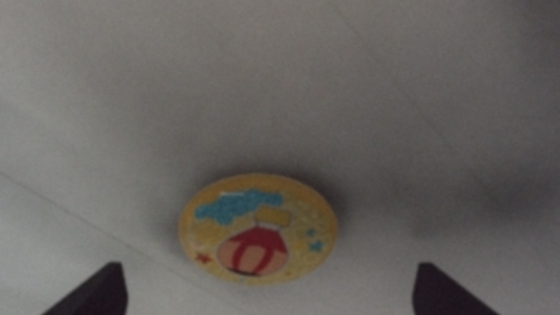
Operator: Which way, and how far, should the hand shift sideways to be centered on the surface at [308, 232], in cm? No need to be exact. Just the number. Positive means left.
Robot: -1
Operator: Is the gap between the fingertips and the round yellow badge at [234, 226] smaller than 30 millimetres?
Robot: yes
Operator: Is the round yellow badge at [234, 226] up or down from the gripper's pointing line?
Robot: up
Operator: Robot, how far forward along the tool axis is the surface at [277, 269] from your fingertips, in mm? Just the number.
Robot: 10
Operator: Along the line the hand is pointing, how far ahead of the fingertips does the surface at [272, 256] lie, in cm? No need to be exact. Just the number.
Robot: 1
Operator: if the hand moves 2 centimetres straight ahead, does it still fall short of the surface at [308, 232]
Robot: no
